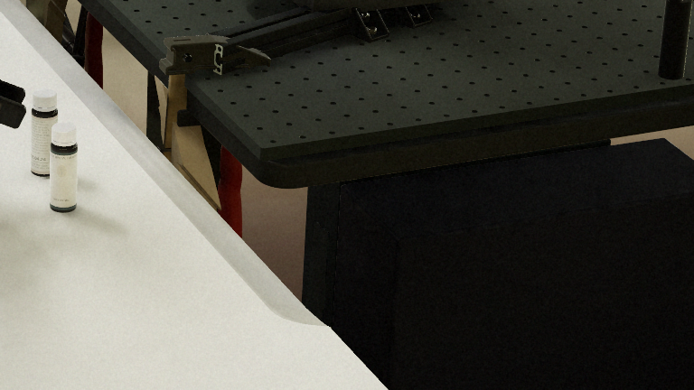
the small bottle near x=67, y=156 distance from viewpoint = 7.8 feet
